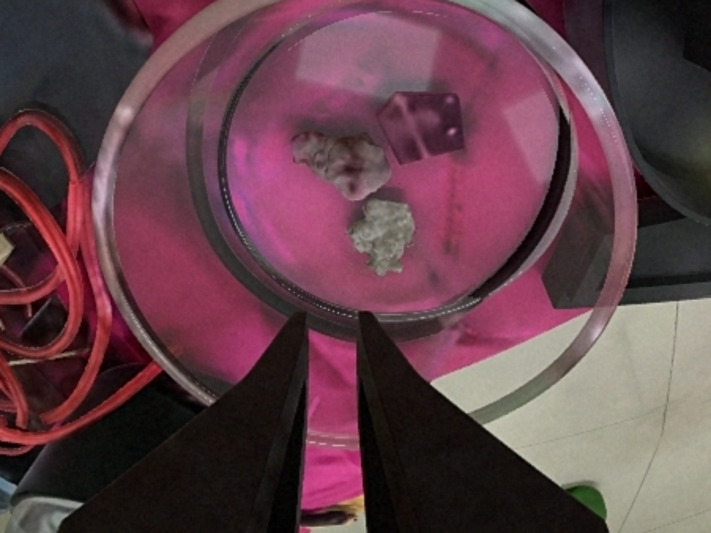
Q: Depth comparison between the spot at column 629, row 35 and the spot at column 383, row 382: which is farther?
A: the spot at column 629, row 35
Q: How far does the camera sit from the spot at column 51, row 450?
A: approximately 200mm
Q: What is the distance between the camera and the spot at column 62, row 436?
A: approximately 197mm
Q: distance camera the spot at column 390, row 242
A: approximately 192mm
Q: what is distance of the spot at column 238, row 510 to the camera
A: approximately 47mm
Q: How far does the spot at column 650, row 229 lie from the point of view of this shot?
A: approximately 163mm
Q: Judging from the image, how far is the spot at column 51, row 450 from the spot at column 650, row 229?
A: approximately 275mm
